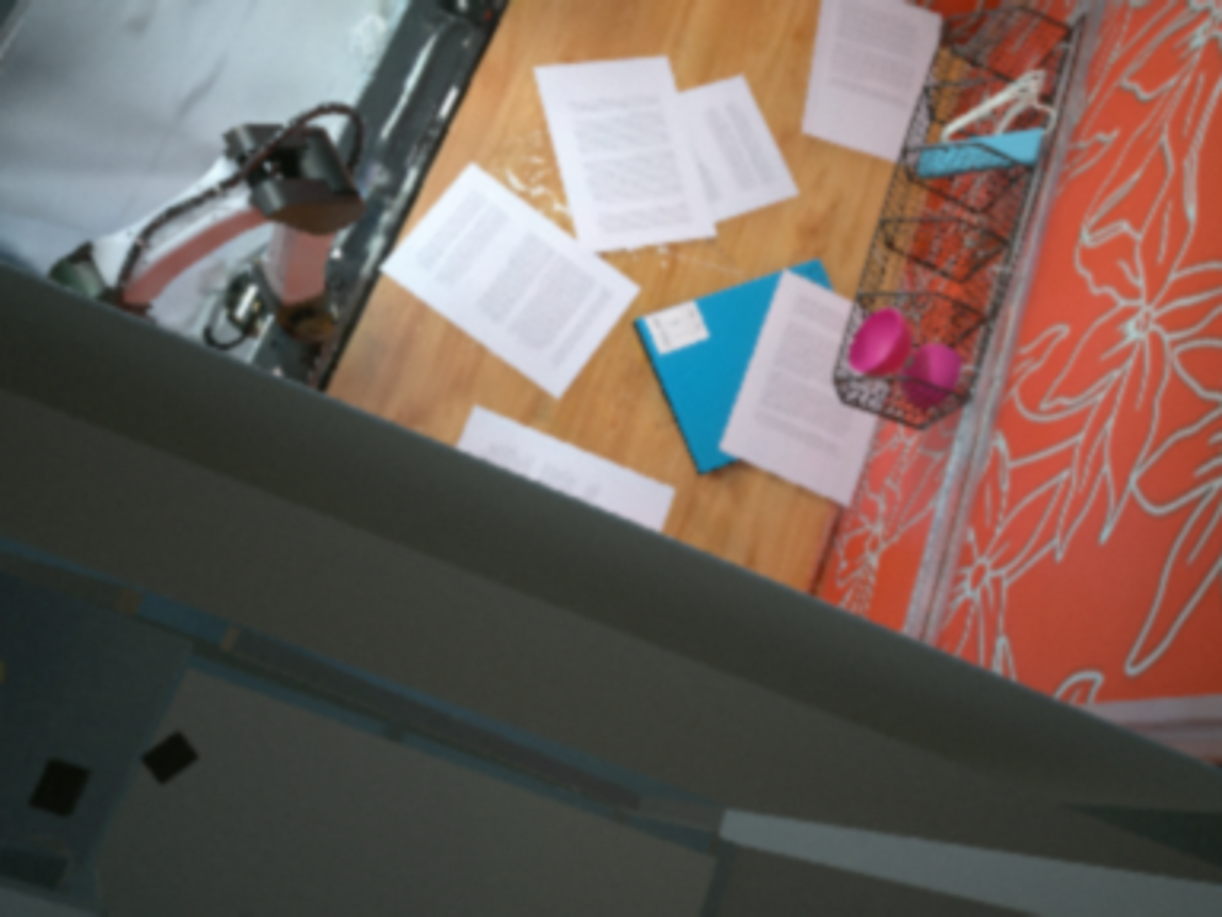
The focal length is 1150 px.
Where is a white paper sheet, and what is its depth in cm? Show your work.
Pixel: (459, 240)
Edges: (427, 216), (598, 343)
Size in pixels = sqrt((598 - 427)**2 + (343 - 216)**2) = 213 px
Physical size ~ 29.2 cm
Depth = focal length * physical size / size in pixels = 1150 * 29.2 / 213 = 157.7 cm
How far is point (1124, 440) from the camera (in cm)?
102.5
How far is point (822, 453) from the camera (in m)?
1.663
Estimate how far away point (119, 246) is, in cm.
111.7
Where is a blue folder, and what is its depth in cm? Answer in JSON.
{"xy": [692, 380], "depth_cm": 162.7}
